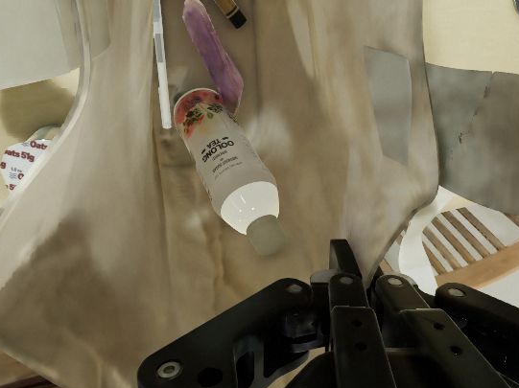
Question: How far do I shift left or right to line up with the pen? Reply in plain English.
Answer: Just about 16.4 cm to the left.

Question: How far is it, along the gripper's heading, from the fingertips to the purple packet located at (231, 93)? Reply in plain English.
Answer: Roughly 25.2 cm ahead of the tips.

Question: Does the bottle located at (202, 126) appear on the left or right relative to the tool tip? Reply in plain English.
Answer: left

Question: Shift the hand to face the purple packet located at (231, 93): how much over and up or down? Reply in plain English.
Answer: Move 8.8 cm to the left and 7.4 cm up to align with the purple packet located at (231, 93).

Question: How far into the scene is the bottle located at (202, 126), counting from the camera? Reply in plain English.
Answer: It's 36.9 cm away.

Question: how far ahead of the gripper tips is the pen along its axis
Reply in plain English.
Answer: Looks like 26.1 cm.

